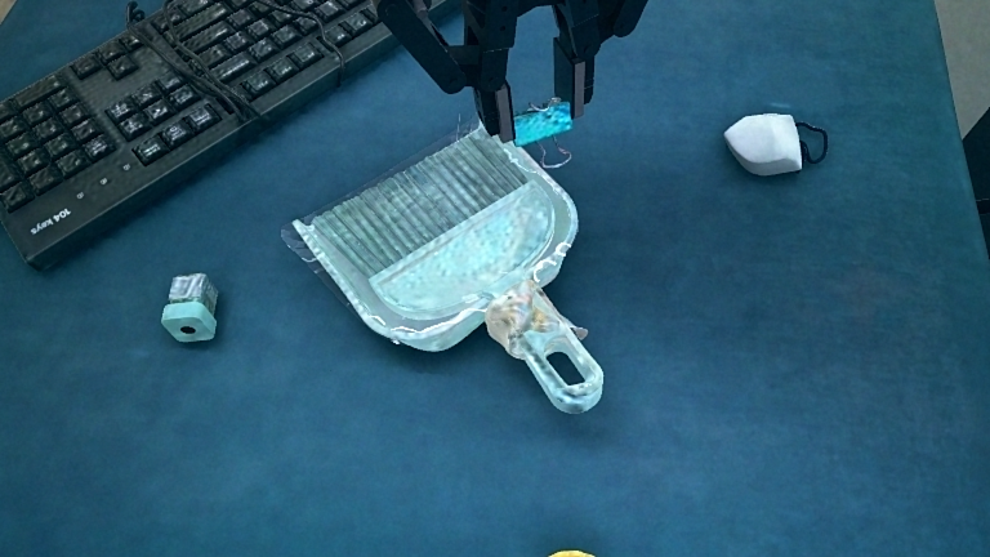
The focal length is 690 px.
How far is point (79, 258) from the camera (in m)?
0.438
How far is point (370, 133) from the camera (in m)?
0.474
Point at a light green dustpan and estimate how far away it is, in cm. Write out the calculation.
Position in the image: (393, 262)
Endpoints: (408, 345), (564, 189)
Span in the image = sqrt((564 - 408)^2 + (345 - 189)^2) = 221 px
True span: about 12.9 cm
Depth = focal length * true span / span in the image = 690 * 12.9 / 221 = 40.3 cm
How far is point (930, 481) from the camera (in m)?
0.349
